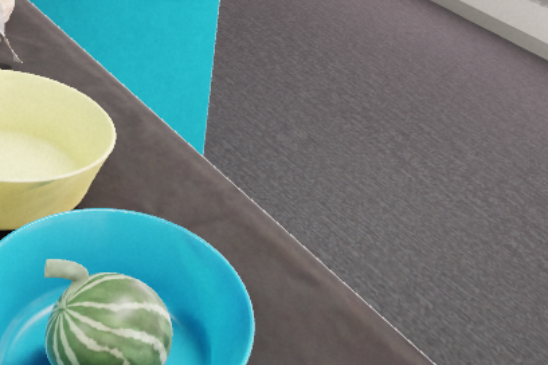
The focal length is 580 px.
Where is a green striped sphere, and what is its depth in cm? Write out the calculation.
Position in the image: (128, 329)
Endpoints: (45, 328), (171, 328)
Apparent size = 171 - 45 = 126 px
Physical size: about 5.0 cm
Distance = focal length * physical size / apparent size = 580 * 5.0 / 126 = 23.0 cm
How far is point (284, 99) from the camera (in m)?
2.029
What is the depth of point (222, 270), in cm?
28.6
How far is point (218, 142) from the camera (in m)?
1.626
